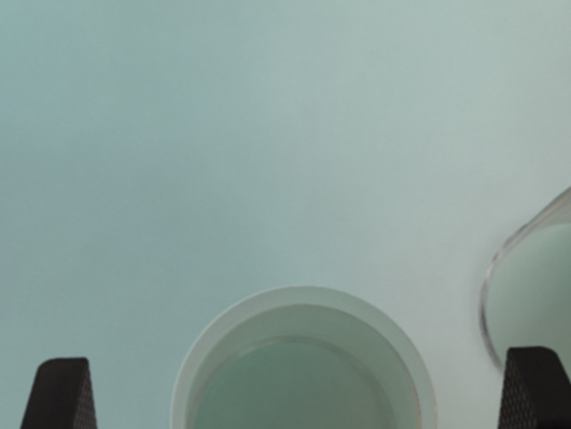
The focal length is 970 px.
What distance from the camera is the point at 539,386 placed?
0.152m

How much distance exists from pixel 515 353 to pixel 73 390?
0.071 meters

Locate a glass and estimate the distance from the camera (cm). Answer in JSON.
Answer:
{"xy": [276, 411], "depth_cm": 18.8}

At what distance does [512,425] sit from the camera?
0.524 ft

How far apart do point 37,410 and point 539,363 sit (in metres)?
0.079

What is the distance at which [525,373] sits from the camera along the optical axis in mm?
155

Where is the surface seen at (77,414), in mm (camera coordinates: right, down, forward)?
(-32, 30, 148)

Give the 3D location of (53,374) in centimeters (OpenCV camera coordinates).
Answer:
(-3.7, 2.5, 15.5)

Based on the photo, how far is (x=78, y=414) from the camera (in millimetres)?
150

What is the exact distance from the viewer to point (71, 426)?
145 millimetres

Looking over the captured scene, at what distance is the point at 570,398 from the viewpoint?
15.0 centimetres

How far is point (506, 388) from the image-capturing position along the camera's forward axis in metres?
0.162

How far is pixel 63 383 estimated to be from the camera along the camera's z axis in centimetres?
15.3
